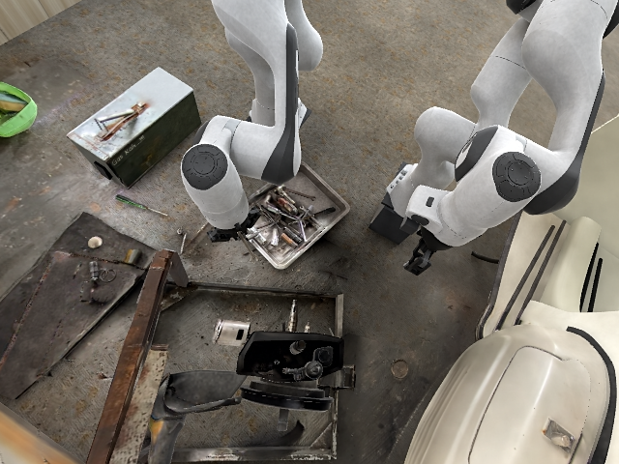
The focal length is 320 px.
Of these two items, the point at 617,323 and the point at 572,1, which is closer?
the point at 572,1

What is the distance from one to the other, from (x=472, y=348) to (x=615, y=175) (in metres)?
0.753

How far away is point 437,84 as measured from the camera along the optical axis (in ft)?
5.371

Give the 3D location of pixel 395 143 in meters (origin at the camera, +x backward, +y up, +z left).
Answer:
(-1.454, 0.408, -0.397)

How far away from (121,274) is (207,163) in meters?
0.783

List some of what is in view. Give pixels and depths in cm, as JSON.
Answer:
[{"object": "dark green box", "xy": [159, 110], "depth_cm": 113.7}, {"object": "dark brown mat", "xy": [70, 313], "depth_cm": 102.7}, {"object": "silver tool tray", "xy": [276, 254], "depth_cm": 118.6}, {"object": "green plastic container", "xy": [5, 129], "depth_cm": 116.0}, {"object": "cream vehicle panel", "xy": [547, 393], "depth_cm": 52.4}]

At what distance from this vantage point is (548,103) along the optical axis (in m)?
1.703

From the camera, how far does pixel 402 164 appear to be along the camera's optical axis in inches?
45.98

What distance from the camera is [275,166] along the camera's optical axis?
55.4 cm

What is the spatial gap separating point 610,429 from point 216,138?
0.788 meters

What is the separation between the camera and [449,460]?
0.583 m

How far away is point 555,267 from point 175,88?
4.672 feet

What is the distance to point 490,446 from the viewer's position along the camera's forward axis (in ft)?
1.741

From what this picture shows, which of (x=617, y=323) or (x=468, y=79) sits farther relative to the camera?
(x=468, y=79)

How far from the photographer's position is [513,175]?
1.346ft

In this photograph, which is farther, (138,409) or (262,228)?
(262,228)

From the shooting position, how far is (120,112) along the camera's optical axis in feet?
3.655

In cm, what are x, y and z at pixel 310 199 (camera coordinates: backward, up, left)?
(-128.9, 13.0, -0.9)
